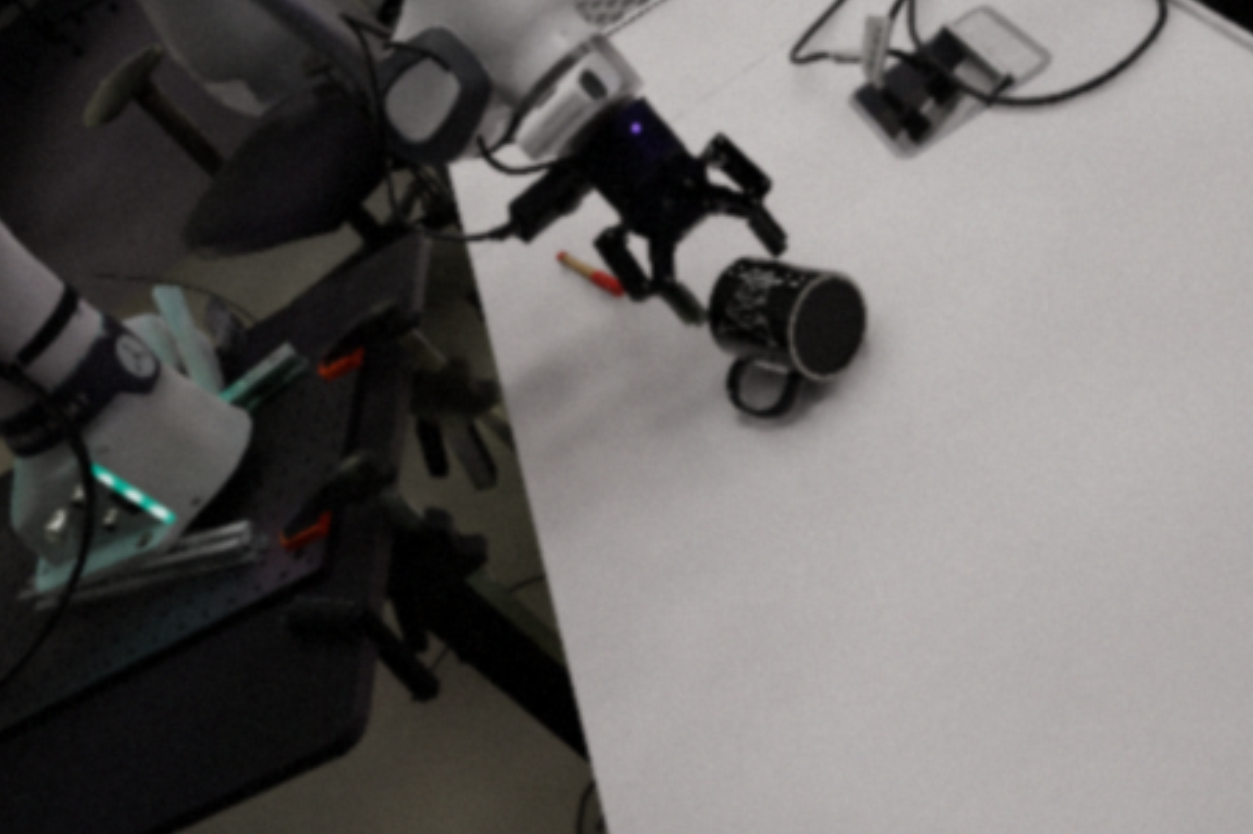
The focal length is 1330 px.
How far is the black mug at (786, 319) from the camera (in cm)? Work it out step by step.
Physical size ≈ 12.0 cm
Edges: (768, 421), (797, 263)
Size in pixels = √((797 − 768)² + (421 − 263)²) = 161 px
Depth = focal length × physical size / size in pixels = 1330 × 12.0 / 161 = 99.1 cm
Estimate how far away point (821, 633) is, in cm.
86.9
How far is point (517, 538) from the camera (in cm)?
239.1
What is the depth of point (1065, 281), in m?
0.963
